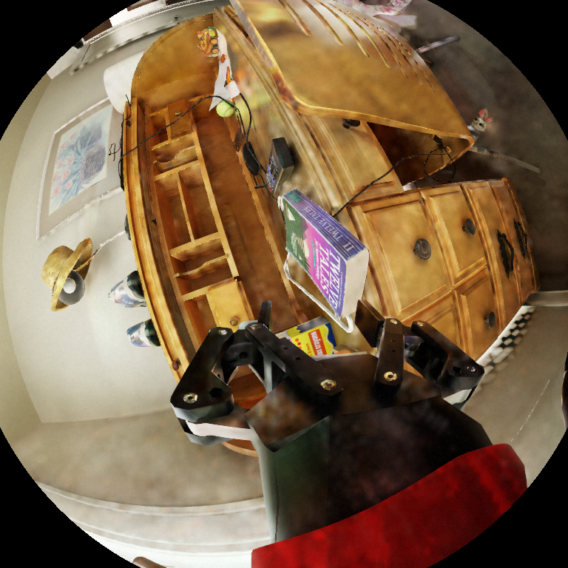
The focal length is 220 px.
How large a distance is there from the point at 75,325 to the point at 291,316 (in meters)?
1.03

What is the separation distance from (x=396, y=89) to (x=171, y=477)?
78.5cm

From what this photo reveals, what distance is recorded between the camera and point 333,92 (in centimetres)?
12.9

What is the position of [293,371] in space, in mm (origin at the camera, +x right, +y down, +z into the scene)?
(4, 33, 79)

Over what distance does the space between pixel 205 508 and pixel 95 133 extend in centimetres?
169.3

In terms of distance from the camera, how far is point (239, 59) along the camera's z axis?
1.007 feet

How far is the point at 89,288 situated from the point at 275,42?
111.0cm

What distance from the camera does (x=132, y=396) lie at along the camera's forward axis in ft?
2.39

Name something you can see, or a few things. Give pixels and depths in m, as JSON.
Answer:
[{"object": "blue grey shoe", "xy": [120, 294], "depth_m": 0.487}, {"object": "straw hat", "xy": [52, 268], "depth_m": 0.430}, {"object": "orange toy vehicle", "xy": [210, 47], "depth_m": 0.383}, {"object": "desk lamp", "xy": [72, 282], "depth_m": 0.515}, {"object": "book", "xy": [312, 227], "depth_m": 0.248}]

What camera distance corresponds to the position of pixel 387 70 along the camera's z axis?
0.15 metres

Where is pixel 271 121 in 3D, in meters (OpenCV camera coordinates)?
(-0.023, -0.288, 0.315)

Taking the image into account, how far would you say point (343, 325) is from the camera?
341 mm

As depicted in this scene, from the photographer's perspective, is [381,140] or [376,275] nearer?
[376,275]

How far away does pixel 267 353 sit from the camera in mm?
96

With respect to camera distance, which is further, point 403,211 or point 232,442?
point 232,442

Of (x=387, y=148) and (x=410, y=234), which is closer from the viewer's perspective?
(x=410, y=234)

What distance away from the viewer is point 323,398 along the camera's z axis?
6.7 centimetres

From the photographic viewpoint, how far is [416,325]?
11.6 cm
